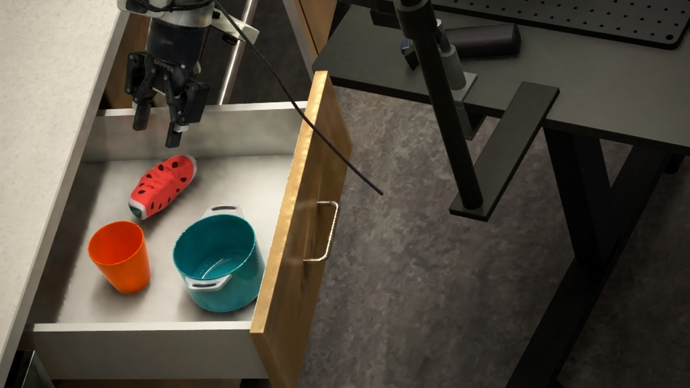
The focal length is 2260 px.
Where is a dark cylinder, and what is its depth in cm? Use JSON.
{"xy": [484, 38], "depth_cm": 314.7}
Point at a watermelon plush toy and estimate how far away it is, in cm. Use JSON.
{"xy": [166, 185], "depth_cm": 312.5}
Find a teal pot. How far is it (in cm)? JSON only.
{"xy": [234, 256], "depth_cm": 306.5}
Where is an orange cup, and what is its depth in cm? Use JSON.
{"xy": [129, 253], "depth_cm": 308.9}
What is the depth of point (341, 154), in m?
3.149
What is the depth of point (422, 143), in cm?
415.2
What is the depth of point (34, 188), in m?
3.019
